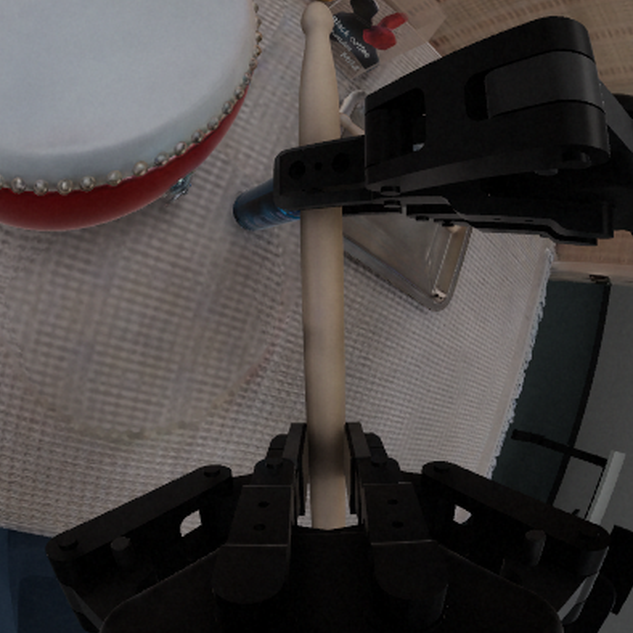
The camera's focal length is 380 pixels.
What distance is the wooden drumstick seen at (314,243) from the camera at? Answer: Around 132 millimetres.
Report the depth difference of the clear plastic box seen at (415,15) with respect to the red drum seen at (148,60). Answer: Around 118 millimetres.
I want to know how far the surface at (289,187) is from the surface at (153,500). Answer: Around 101 millimetres.
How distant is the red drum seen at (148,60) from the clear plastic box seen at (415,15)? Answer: Around 263 millimetres.
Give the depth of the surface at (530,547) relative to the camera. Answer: Around 62 millimetres.
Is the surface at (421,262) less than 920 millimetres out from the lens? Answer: Yes.
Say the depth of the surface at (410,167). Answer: Around 74 millimetres.
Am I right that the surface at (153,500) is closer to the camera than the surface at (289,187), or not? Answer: Yes.
